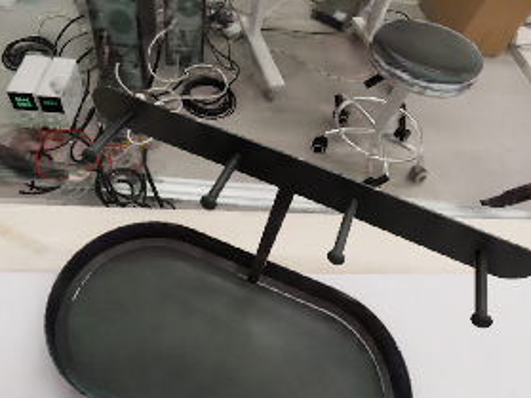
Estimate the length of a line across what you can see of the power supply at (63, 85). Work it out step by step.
Real size ≈ 24.1 cm
Edges: (47, 125), (74, 59)
Size in pixels = √((74 − 47)² + (125 − 59)²) = 71 px
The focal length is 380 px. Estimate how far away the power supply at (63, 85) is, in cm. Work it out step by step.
Depth = focal length × real size ÷ size in pixels = 380 × 24.1 ÷ 71 = 129.0 cm
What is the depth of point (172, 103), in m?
1.435
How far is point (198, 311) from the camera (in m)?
0.332
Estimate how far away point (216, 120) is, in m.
1.410
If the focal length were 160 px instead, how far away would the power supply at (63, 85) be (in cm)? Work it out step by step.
Depth = focal length × real size ÷ size in pixels = 160 × 24.1 ÷ 71 = 54.3 cm
